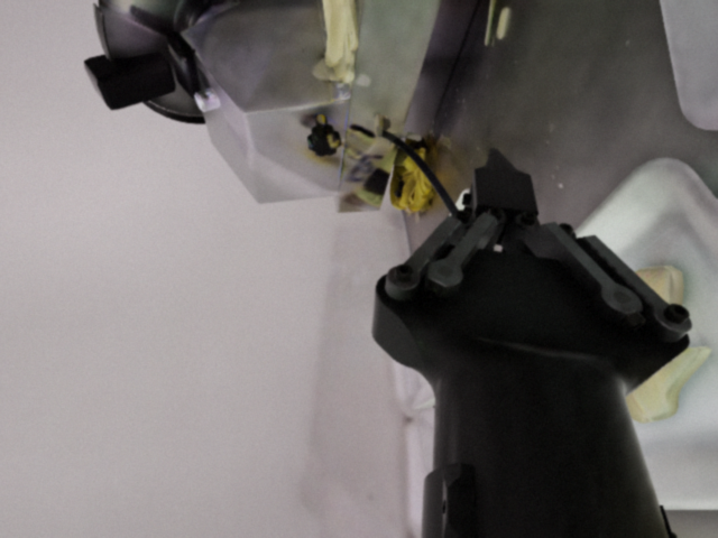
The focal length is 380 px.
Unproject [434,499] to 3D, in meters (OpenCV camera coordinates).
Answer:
(0.017, 0.051, 0.084)

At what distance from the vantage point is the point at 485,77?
0.397m

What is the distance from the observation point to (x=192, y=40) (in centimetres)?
47.5

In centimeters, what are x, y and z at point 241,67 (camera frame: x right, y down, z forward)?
(-14.5, -24.9, 47.2)

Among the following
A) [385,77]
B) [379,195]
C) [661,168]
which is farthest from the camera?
[379,195]

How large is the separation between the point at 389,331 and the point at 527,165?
0.886 feet

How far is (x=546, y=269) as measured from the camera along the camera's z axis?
12.8 centimetres

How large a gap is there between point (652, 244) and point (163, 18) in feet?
1.862

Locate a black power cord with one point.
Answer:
(427, 174)

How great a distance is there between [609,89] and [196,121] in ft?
1.871

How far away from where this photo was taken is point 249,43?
47.9 centimetres

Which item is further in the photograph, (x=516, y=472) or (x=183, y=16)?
(x=183, y=16)

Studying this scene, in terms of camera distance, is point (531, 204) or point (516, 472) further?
point (531, 204)

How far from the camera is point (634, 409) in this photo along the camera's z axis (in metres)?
0.218

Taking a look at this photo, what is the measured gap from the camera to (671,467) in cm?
19.7

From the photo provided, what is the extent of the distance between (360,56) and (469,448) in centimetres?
41.3

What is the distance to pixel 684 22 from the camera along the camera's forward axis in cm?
17.3

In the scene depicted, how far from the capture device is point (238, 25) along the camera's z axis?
0.486 m
